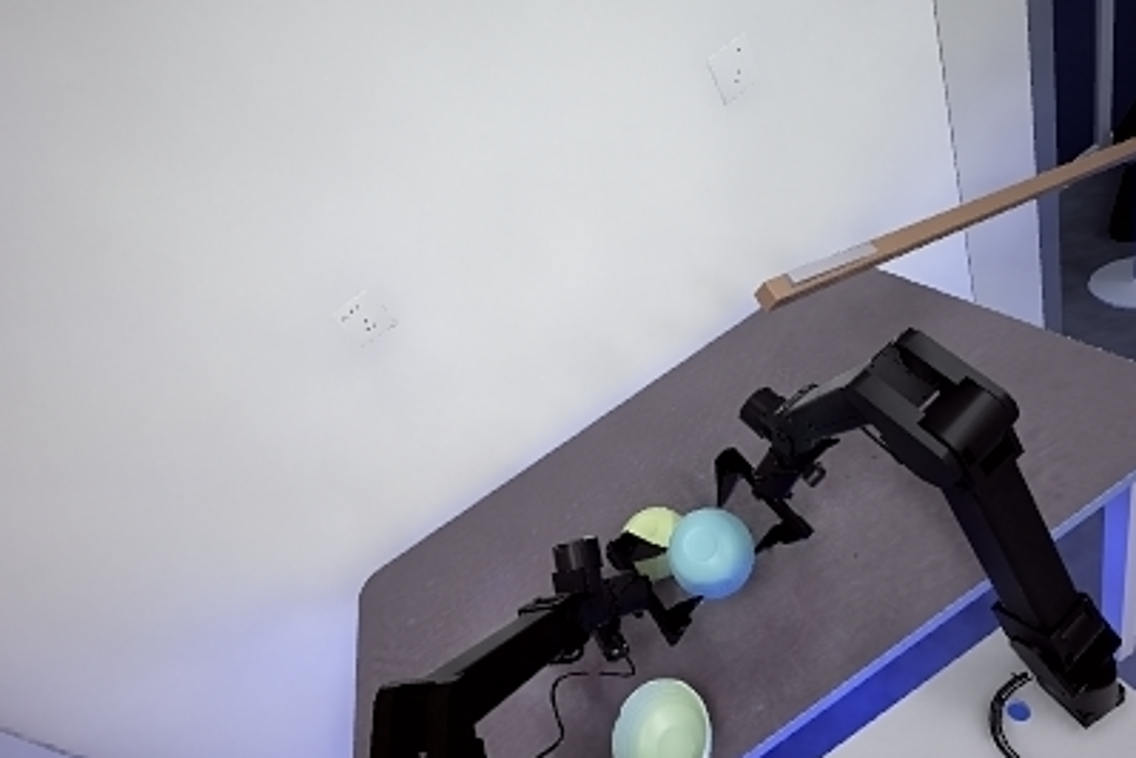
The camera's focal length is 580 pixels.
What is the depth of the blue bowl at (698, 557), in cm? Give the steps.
Actual size ~ 12.5 cm
Opposite edges: (711, 510), (711, 598)
Size in pixels = 598 - 510 = 88 px
Depth = focal length * actual size / size in pixels = 580 * 12.5 / 88 = 82.4 cm
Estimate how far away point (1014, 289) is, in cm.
171.5
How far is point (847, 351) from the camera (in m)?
1.167
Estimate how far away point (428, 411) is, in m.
1.232
